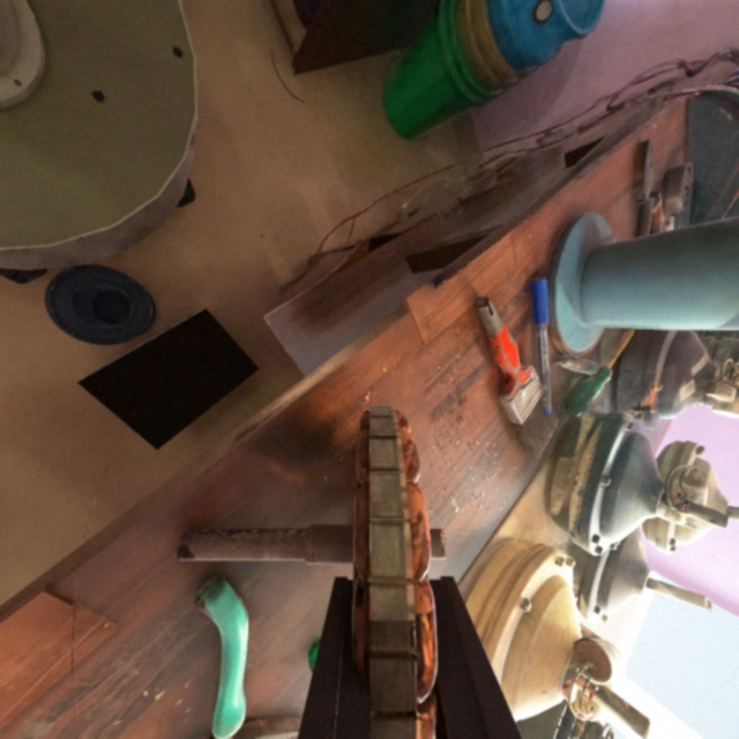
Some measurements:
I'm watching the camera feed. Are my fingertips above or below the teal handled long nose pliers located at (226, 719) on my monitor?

In the image, the fingertips are above the teal handled long nose pliers located at (226, 719).

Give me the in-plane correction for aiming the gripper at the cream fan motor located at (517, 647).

Shift 12.5 cm right and 18.9 cm down.

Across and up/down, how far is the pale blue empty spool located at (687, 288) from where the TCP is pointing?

Go 25.2 cm right and 12.8 cm up.

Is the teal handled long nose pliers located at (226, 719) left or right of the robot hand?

Confirmed: left.

